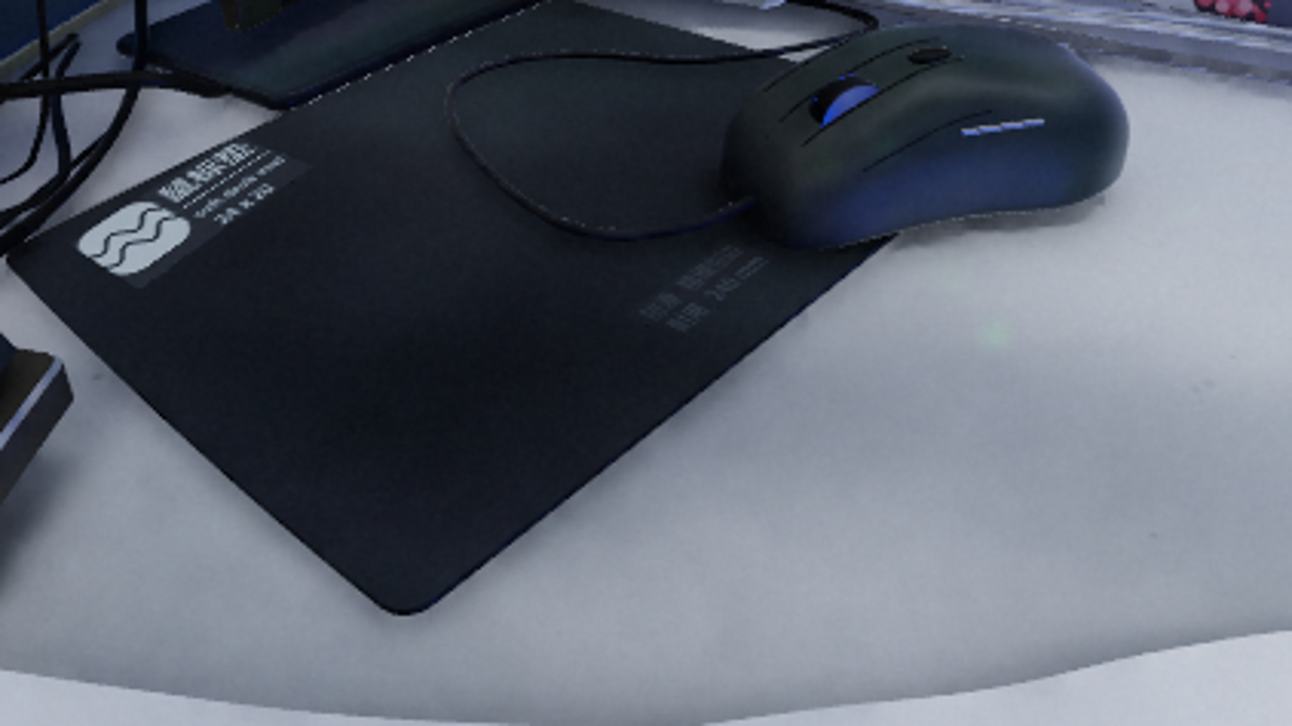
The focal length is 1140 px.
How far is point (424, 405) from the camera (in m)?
0.24
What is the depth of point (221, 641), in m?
0.19
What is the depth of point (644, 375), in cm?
24.9
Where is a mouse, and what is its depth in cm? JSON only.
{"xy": [825, 148], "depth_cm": 28.2}
